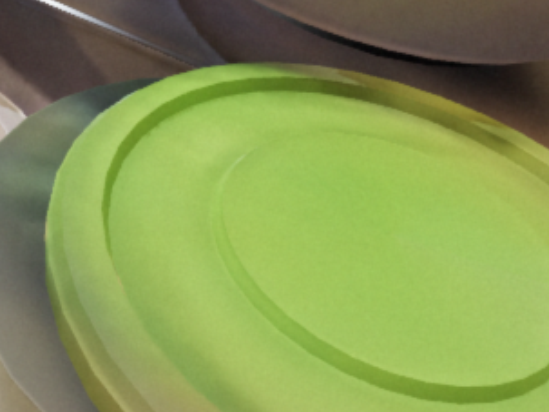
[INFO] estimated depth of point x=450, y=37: 25.1 centimetres
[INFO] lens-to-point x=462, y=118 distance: 22.7 centimetres
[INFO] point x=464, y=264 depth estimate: 17.0 centimetres
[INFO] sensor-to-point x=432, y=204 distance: 18.7 centimetres
